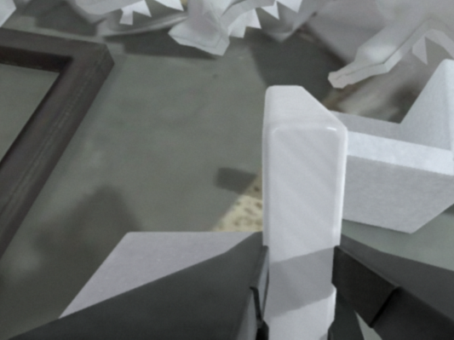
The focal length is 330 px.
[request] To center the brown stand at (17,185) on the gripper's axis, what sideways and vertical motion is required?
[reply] 238 mm to the left / 55 mm down
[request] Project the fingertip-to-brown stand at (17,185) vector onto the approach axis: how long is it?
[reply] 191 mm
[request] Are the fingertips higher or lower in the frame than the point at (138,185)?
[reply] lower
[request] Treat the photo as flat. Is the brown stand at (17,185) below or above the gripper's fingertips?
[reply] above
